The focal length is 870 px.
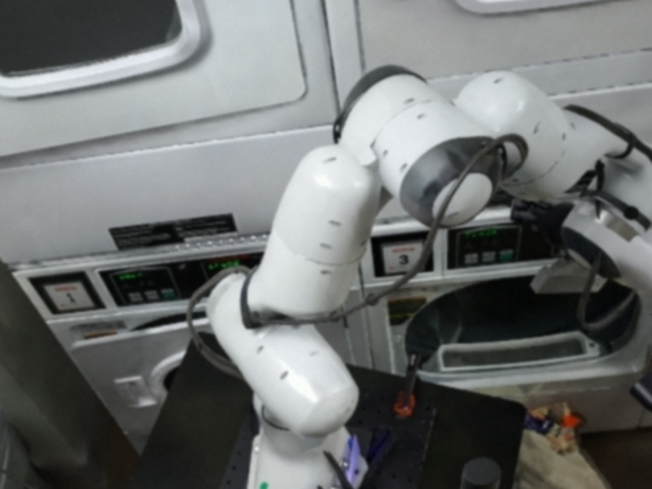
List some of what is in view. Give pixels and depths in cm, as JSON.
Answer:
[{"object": "crumpled cloth", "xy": [565, 419], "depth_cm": 220.4}]

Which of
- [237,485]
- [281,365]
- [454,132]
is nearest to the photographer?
[454,132]

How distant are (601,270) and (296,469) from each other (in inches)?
20.01

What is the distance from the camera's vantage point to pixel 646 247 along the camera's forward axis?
1.191 meters

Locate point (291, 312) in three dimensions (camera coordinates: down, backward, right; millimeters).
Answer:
(78, -1003, -40)

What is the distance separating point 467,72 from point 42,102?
2.104 feet

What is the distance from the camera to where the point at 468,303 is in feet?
8.121

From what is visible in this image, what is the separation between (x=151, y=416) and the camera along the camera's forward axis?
83.26 inches

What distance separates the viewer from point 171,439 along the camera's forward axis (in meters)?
1.463

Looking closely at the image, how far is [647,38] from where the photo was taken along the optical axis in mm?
1320

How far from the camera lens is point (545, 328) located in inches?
93.78

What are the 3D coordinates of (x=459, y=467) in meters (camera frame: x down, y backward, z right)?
(0.353, -1.388, 0.211)

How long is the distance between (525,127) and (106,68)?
2.052 feet

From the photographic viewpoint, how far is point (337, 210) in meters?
0.919

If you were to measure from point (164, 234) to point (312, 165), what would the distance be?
756mm

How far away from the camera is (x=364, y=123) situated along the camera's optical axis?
0.952 m

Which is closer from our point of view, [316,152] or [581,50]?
[316,152]

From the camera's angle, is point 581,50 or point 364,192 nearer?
point 364,192
